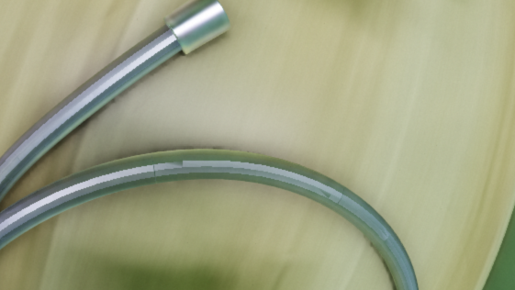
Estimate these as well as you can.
How wide must the gripper open to fit around the metal coupling nut? Tell me briefly. Answer: The width of the metal coupling nut is 2.5 cm.
Tell me the distance from the camera to the metal coupling nut. Answer in a sentence. Answer: Looking through the camera, the metal coupling nut is about 15.3 cm away.
How far from the camera would you say the silver metal shower hose is? Answer in a sentence. Answer: The camera sees the silver metal shower hose at a depth of 16.4 cm.
